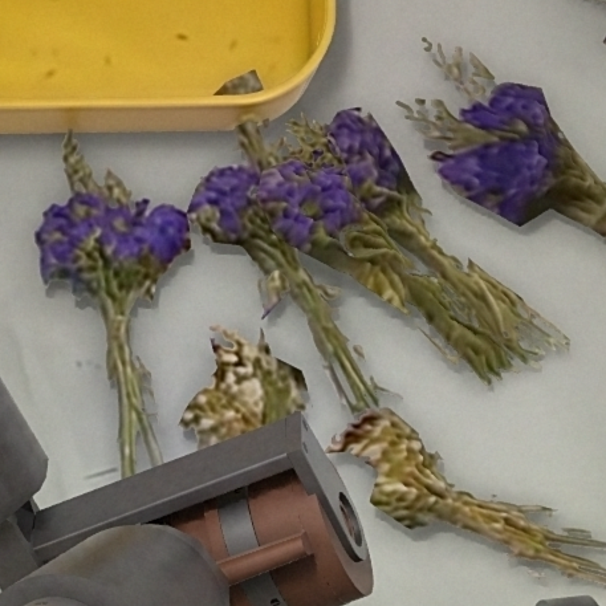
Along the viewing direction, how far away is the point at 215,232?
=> 1.85 m
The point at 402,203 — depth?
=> 1.85 m
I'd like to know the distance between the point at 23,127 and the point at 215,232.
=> 0.11 m
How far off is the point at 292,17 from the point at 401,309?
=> 0.17 m
